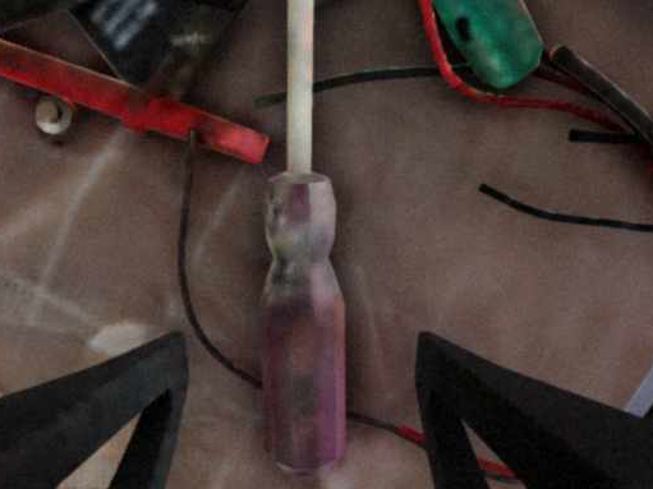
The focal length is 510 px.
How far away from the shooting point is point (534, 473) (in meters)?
0.07

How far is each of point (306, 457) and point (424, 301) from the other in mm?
56

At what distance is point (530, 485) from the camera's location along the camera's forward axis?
0.217 feet

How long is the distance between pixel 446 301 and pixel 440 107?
0.06 m

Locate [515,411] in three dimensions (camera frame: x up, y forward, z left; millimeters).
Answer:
(-22, 70, -25)

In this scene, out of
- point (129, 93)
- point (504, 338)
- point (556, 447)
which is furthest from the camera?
point (504, 338)

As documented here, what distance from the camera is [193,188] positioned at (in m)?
0.15

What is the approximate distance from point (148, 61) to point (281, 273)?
2.32 inches

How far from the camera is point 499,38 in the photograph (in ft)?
0.43

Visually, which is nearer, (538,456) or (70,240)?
(538,456)

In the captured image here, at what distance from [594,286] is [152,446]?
0.430 feet

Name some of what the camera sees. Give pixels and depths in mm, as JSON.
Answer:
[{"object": "purple clear screwdriver", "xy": [295, 199], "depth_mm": 122}, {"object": "red test probe", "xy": [139, 104], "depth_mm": 136}, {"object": "small cylinder", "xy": [46, 110], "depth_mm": 138}]

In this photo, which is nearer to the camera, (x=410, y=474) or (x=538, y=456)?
(x=538, y=456)

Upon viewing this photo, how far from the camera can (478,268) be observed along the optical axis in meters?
0.15

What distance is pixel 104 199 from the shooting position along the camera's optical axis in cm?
14.9

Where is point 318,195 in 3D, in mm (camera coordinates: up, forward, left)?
(12, 123, 2)

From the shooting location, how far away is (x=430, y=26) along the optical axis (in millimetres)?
113

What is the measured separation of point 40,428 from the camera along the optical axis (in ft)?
0.20
